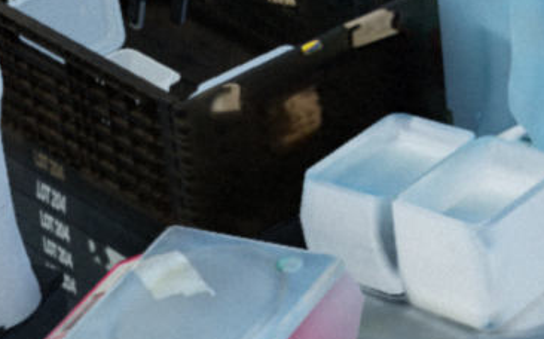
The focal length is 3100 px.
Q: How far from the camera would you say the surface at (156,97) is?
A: Estimated at 353 centimetres.
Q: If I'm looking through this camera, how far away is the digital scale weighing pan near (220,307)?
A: Estimated at 334 centimetres.
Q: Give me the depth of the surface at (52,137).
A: It's about 378 centimetres away.
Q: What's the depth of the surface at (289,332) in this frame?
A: Roughly 329 centimetres from the viewpoint.
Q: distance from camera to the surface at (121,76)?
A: Close to 358 centimetres.
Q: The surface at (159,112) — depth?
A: Around 353 centimetres.
